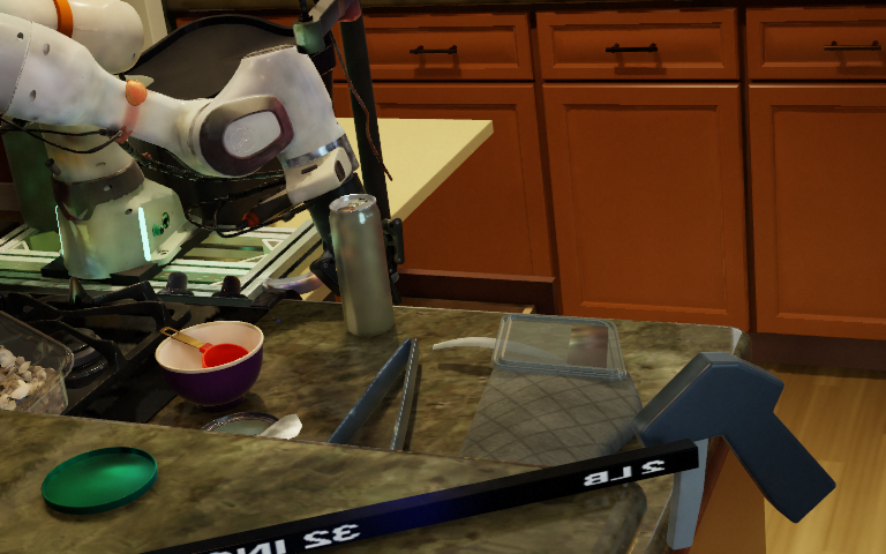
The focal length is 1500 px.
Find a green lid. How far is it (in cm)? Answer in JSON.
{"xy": [134, 473], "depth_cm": 112.3}
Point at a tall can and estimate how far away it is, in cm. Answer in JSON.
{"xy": [365, 261], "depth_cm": 165.1}
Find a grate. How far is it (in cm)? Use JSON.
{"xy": [73, 301], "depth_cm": 175.0}
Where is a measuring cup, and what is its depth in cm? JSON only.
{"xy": [211, 352], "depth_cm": 157.1}
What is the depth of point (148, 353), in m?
1.673
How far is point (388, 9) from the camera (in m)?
3.348
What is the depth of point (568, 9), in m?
3.192
